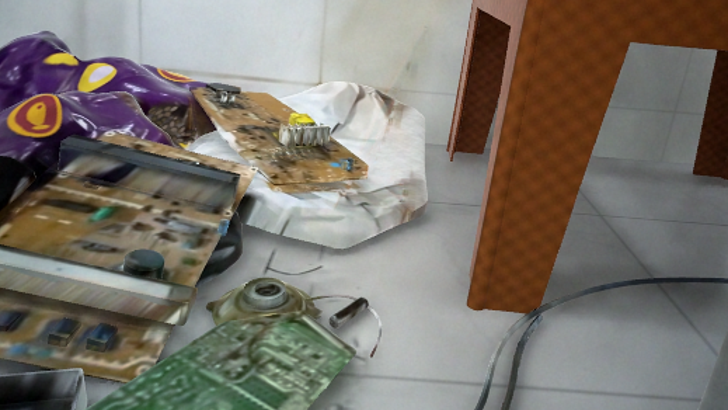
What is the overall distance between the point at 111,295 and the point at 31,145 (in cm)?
23.7

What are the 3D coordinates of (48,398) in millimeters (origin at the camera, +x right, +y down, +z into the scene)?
(-213, 130, 379)

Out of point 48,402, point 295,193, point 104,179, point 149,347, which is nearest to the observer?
point 48,402

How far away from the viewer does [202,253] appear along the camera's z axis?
50.9 cm

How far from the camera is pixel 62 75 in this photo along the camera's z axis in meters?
0.784

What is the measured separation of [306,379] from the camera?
39.2cm

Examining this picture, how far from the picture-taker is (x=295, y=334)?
0.433 metres

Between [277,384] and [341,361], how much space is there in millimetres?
55

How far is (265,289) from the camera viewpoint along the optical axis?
0.488 metres

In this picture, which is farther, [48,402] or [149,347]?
[149,347]

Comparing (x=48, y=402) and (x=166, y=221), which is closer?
(x=48, y=402)

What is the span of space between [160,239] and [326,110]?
1.317 feet

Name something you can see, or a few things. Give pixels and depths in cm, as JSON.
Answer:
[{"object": "brown circuit board", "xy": [107, 236], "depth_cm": 50.4}]

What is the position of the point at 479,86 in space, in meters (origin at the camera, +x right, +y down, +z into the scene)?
(0.198, -0.205, 0.919)

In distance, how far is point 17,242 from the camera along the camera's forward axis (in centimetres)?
48.1

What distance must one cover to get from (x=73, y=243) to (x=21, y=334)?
0.312ft

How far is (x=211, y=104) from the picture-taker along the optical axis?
0.750 metres

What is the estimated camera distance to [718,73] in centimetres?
87.2
